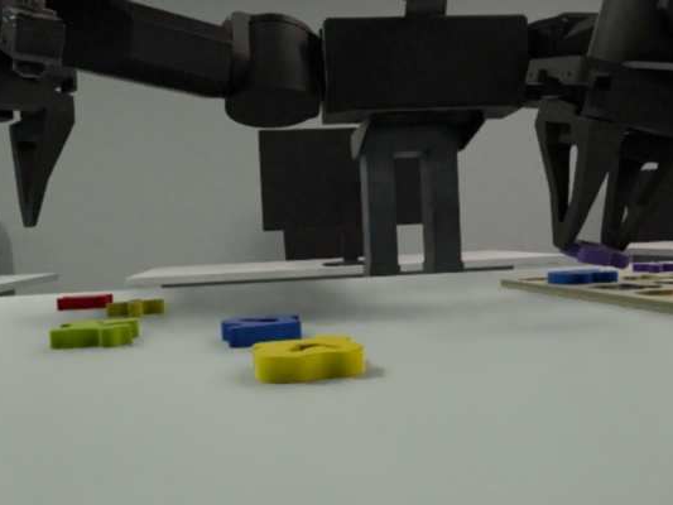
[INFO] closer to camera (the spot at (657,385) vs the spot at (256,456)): The spot at (256,456).
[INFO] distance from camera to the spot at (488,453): 132 mm.
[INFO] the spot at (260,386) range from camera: 200 mm.
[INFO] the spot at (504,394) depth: 178 mm.
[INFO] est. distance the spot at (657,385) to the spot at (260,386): 108 mm.
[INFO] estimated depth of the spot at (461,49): 871 mm.
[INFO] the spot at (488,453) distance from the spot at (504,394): 48 mm.
